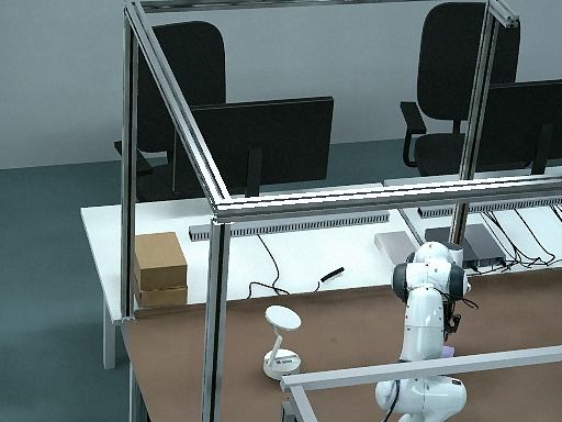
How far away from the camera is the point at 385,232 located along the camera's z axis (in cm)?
533.1

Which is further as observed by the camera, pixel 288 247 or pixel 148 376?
pixel 288 247

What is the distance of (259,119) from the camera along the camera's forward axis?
16.882ft

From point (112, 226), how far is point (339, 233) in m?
0.859

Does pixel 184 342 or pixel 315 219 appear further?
pixel 315 219

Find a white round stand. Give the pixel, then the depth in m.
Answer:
(283, 359), 4.555 m

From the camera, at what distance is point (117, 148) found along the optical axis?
5.830 m

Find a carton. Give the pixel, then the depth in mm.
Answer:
(160,253), 4795 mm

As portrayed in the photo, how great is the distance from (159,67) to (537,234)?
2.157 m

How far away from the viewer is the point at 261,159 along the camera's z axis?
524.3 cm

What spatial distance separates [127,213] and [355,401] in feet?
3.104

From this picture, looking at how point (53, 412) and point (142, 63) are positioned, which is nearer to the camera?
point (53, 412)

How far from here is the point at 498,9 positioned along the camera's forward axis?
4371 millimetres

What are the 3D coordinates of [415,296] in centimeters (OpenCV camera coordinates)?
(37.6, 23.8, 389.9)

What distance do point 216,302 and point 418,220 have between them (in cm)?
222.6

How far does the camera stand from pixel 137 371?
4.494 metres

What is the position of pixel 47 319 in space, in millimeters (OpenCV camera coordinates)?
(-992, 460, 5930)

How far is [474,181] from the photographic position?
3351 millimetres

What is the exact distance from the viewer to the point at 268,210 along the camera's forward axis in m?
3.201
